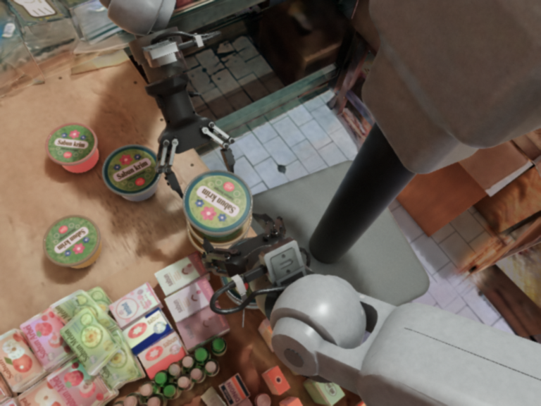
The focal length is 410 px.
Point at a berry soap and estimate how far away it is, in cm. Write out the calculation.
Position in the image: (43, 322)
Opposite edges: (35, 315), (64, 362)
Size in pixels = √((64 − 35)² + (362 − 315)²) = 55 px
Real size ≈ 9.3 cm
Depth = focal length × real size ÷ size in pixels = 410 × 9.3 ÷ 55 = 69.3 cm
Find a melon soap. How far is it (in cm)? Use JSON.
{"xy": [118, 364], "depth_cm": 67.7}
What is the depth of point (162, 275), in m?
0.73
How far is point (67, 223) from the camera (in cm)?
75.9
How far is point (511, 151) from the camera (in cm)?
117.8
